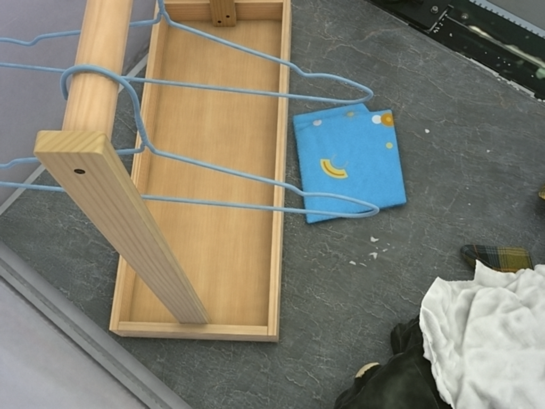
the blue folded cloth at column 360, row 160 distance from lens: 94 centimeters.
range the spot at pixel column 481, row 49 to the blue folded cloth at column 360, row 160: 30 centimeters.
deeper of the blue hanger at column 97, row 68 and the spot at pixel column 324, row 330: The spot at pixel column 324, row 330.
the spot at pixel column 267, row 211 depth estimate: 93 centimeters.
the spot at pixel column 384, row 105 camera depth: 99 centimeters.
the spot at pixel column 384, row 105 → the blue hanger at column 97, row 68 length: 70 centimeters.
